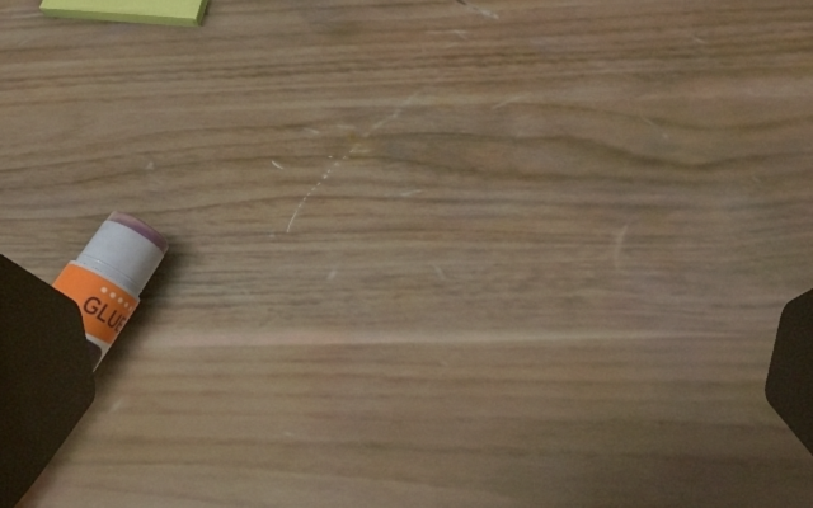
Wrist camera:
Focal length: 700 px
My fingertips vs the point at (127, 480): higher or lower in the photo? higher
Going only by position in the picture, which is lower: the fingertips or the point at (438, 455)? the point at (438, 455)
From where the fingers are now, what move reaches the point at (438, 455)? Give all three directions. 0.008 m right; 0.114 m down; 0.128 m forward
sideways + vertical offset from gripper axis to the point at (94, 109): 0.138 m left; 0.019 m down
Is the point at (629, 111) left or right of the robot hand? right
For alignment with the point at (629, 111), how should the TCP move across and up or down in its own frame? 0.091 m right; 0.017 m down
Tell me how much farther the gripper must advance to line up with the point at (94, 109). 0.240 m
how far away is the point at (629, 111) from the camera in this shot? 0.297 m
